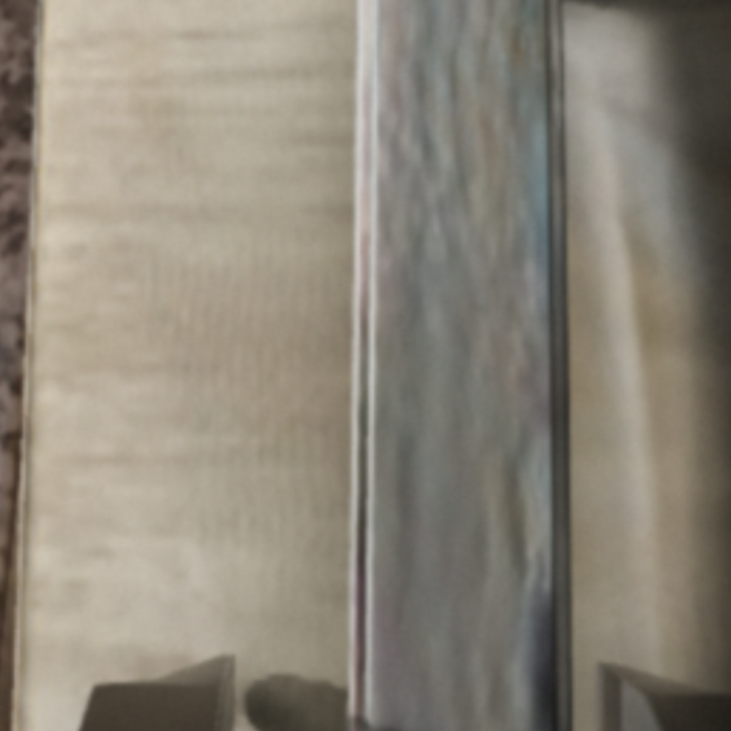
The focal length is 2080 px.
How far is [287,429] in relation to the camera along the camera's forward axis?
0.239 meters

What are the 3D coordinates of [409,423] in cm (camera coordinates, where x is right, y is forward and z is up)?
(0.4, 21.4, -0.6)

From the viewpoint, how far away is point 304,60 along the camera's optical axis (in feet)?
0.807

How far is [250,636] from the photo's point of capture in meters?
0.235

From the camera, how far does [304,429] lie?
23.9cm

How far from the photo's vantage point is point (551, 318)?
216 mm

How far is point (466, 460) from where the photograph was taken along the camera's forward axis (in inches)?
8.39

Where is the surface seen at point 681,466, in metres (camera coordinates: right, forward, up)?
(0.036, 0.240, -0.011)

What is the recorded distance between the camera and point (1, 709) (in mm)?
248

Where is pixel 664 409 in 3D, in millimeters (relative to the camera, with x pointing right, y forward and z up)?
(34, 241, -5)

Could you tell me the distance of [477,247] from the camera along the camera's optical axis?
0.217 meters

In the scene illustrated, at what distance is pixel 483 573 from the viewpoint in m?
0.212
